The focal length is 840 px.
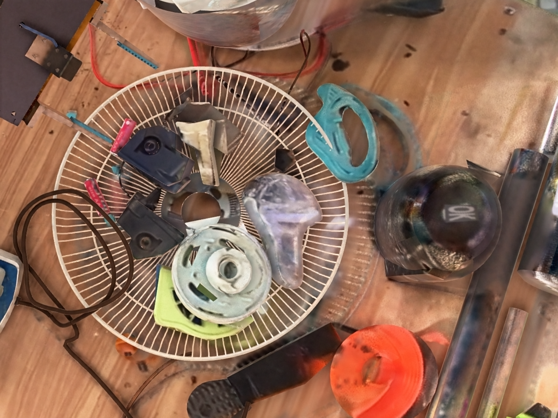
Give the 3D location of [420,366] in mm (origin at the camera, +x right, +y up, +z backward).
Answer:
(163, -182, -960)

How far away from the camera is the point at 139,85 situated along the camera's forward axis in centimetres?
99.2

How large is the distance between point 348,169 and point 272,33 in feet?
0.609

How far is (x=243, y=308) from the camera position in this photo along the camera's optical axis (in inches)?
37.12

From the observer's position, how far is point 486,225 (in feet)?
2.858

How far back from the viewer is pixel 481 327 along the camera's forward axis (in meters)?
0.952

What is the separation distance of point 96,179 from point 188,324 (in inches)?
7.91

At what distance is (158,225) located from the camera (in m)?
0.956

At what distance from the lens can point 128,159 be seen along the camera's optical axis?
956mm

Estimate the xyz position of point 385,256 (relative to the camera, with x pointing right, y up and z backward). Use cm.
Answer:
(12.6, -5.6, -98.5)

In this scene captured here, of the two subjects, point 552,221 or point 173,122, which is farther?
point 173,122

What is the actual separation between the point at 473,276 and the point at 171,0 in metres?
0.464

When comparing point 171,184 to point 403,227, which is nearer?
point 403,227

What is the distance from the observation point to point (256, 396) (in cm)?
92.0

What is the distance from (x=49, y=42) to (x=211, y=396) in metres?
0.413

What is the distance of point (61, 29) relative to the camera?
837 mm

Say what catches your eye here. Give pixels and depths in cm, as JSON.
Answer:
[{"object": "black dome", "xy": [430, 232], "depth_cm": 86.8}, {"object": "thin pole", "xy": [516, 320], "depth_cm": 97.7}, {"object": "white wire fan guard", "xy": [227, 191], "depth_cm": 97.1}, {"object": "pale round slotted disc", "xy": [246, 294], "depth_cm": 94.8}, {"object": "navy plastic housing", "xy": [158, 157], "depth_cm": 94.7}]

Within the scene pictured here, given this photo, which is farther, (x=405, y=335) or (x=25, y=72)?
(x=405, y=335)
